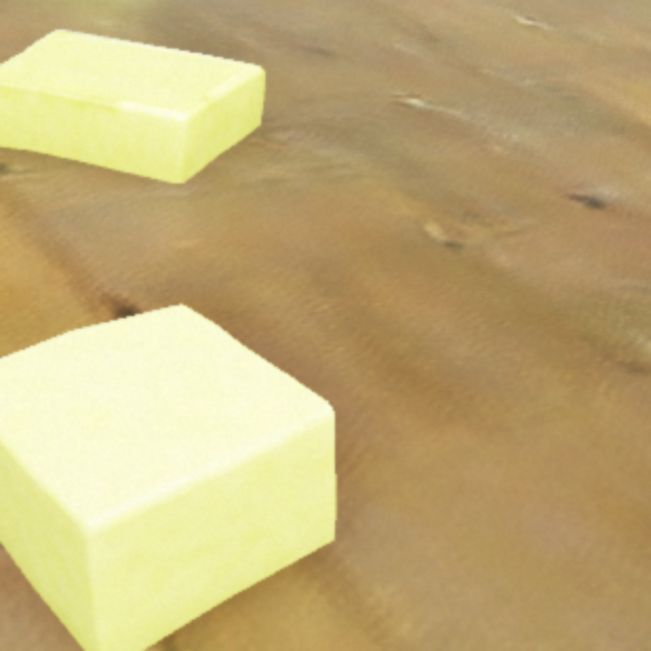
7 centimetres of clearance, enough for the pale yellow block near column 144, row 441?
A) No
B) Yes
Answer: B
How far away from the viewer does the pale yellow block near column 144, row 441 sit?
A) 6 centimetres
B) 12 centimetres
Answer: B
